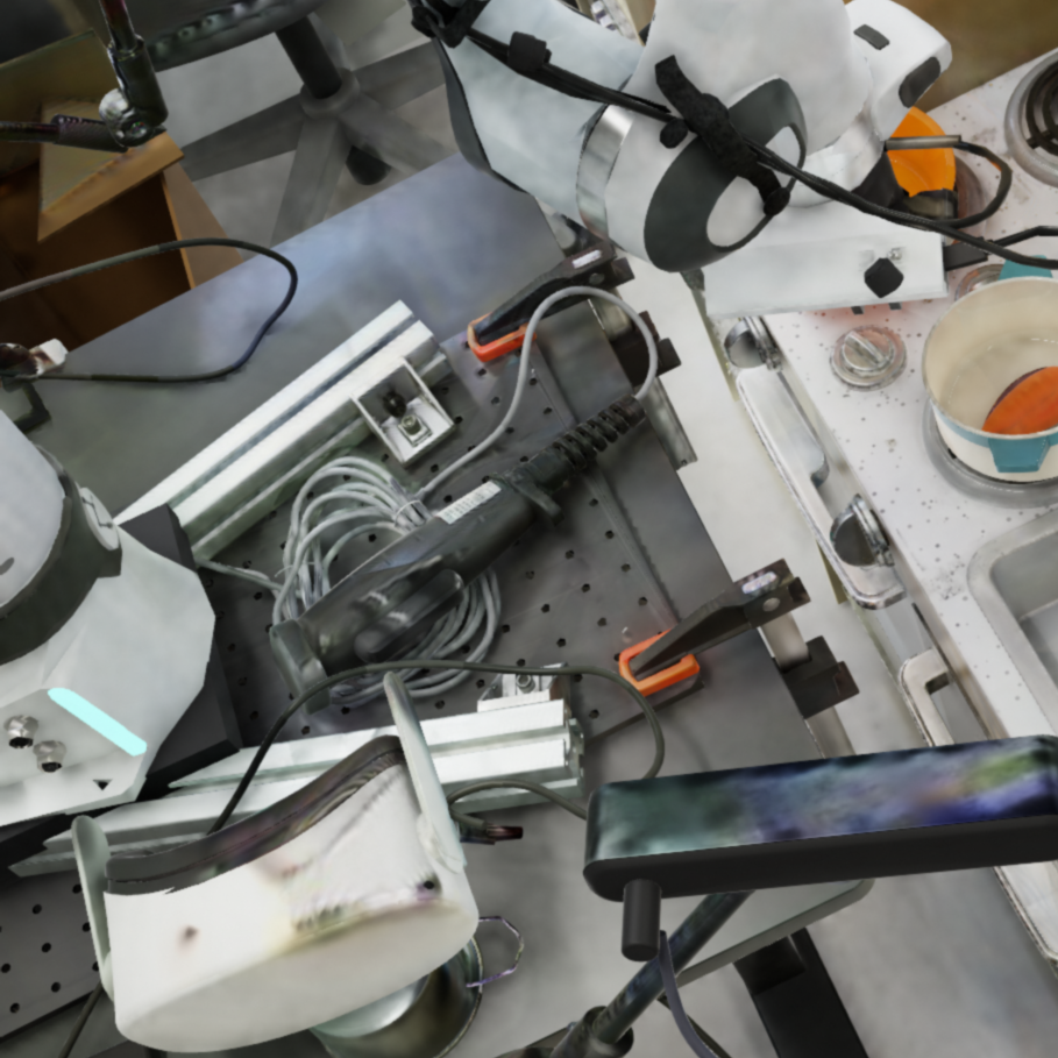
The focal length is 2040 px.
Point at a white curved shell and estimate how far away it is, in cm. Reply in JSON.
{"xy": [331, 901], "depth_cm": 91.6}
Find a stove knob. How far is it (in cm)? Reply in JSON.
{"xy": [864, 357], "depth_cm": 138.5}
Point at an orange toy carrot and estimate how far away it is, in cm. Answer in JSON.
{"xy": [1035, 406], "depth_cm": 129.2}
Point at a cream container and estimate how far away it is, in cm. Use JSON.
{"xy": [1020, 340], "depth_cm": 134.3}
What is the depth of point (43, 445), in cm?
133.4
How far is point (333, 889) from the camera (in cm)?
91.9
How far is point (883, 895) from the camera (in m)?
1.799
